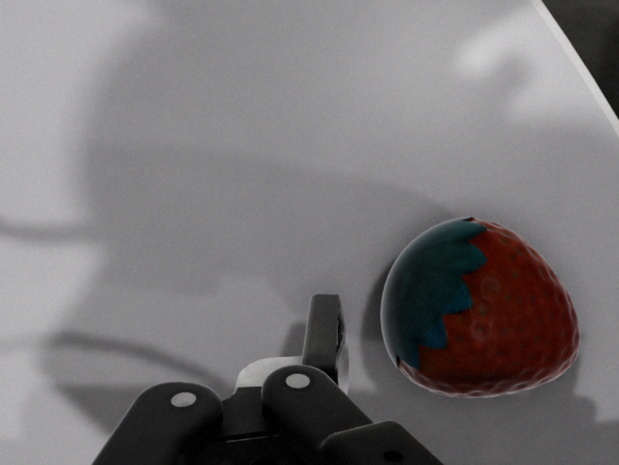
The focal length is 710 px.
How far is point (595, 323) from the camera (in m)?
0.197
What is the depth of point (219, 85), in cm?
18.0
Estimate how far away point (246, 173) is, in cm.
18.7
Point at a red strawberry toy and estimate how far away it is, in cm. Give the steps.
Pixel: (468, 319)
Opposite edges: (382, 331), (564, 285)
Apparent size = sqrt((564 - 382)^2 + (331 - 285)^2) = 188 px
True size: about 4.3 cm
Distance from the camera = focal length * true size / apparent size = 710 * 4.3 / 188 = 16.2 cm
